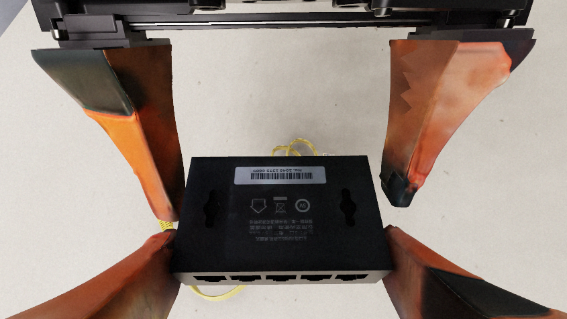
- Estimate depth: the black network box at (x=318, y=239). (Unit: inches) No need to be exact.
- 4 inches.
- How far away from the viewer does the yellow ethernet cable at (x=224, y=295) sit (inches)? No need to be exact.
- 8 inches.
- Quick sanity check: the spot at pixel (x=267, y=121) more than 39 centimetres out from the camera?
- No.
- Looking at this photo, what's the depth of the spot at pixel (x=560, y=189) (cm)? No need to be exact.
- 24 centimetres.
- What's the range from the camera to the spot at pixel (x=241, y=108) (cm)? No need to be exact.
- 29 centimetres.
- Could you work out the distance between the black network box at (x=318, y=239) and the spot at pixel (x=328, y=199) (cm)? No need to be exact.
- 2 centimetres.
